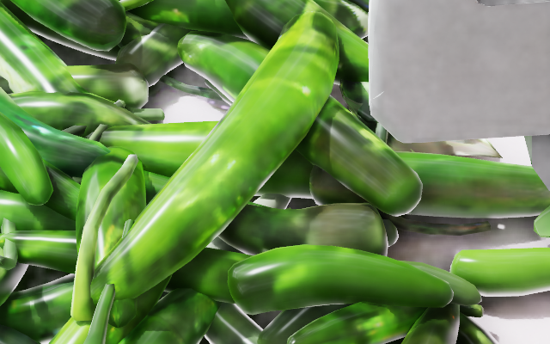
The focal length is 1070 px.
- will need to grip the chili seen at 394,278, how wide is it
I need it in mm.
- 19 mm
- For this image, determine the depth of the chili seen at 394,278.
[A] 214 mm
[B] 347 mm
- B
- Guess the length of the chili seen at 394,278.
[A] 66 mm
[B] 38 mm
- A
